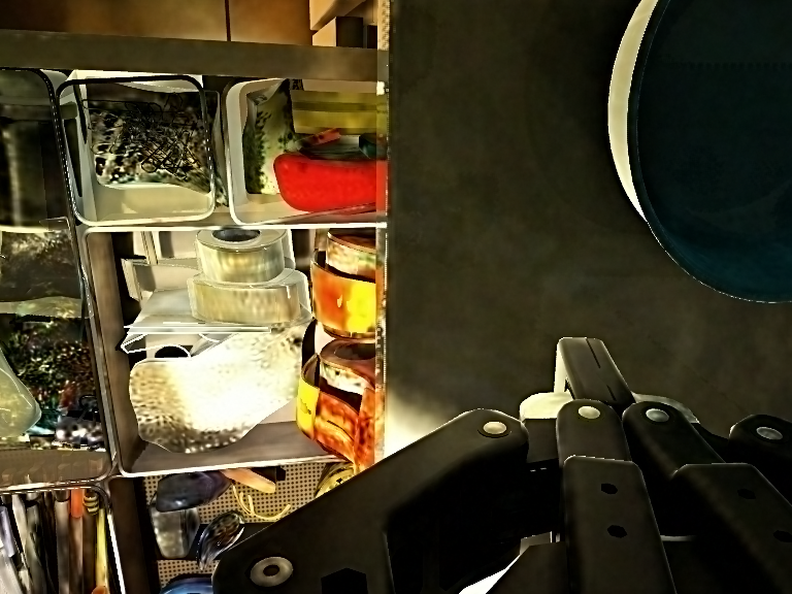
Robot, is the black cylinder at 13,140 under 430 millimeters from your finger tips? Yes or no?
yes
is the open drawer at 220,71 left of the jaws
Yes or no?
yes
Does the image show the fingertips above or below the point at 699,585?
In the image, the fingertips are above the point at 699,585.
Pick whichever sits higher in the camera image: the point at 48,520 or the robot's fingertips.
In the camera image, the robot's fingertips appear higher than the point at 48,520.
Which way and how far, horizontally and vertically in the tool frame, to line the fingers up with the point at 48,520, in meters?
You'd move 0.290 meters to the left and 0.199 meters down.
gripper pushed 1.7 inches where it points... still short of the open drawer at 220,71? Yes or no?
yes
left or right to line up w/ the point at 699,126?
Pretty sure it's right.
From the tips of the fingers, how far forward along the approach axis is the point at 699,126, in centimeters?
Close to 6.6 centimeters.
